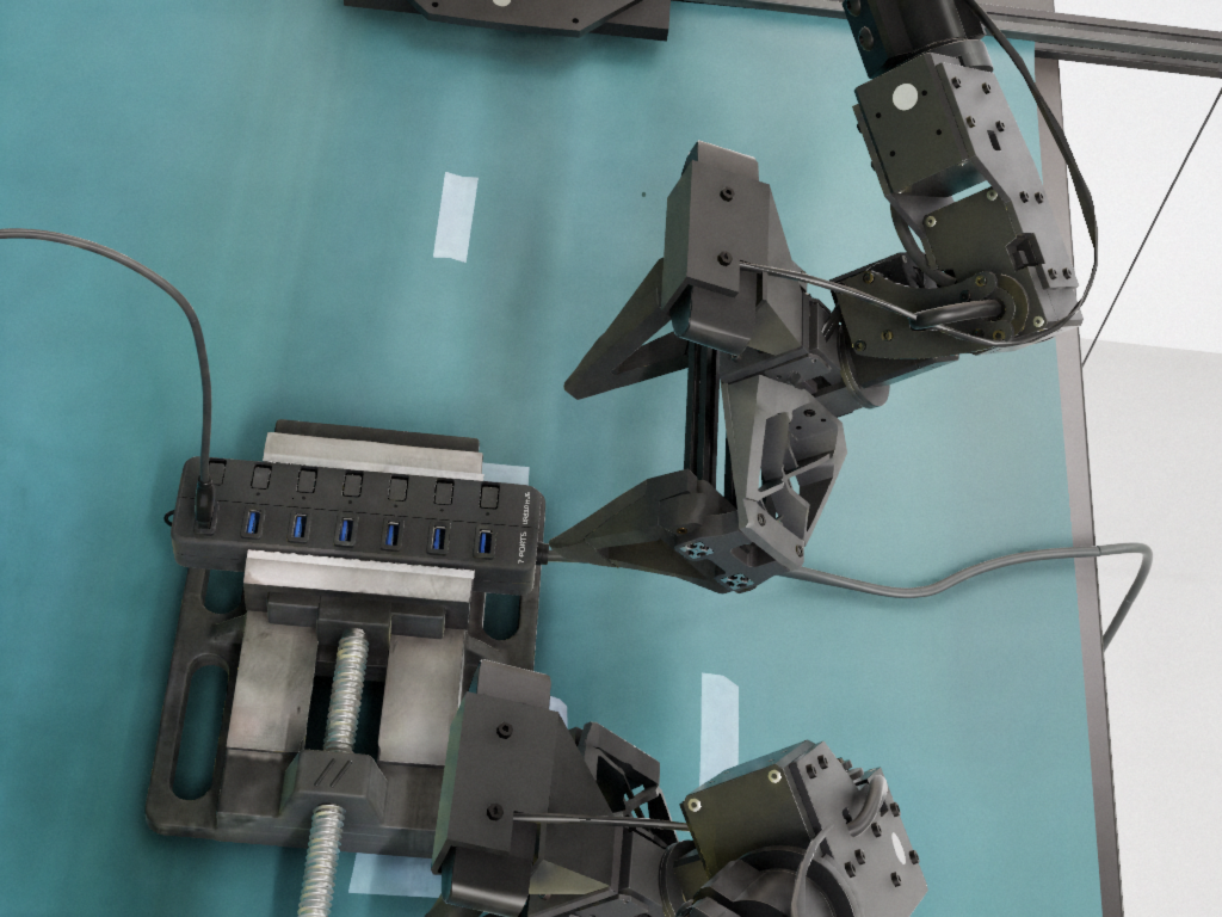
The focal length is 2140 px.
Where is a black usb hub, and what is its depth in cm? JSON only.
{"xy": [492, 523], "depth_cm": 96.9}
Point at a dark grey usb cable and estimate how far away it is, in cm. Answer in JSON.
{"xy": [81, 244], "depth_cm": 79.7}
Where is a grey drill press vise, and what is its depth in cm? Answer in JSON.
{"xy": [314, 801], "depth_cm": 89.8}
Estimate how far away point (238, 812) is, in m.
0.91
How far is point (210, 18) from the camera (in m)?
1.21
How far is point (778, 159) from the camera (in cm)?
118.7
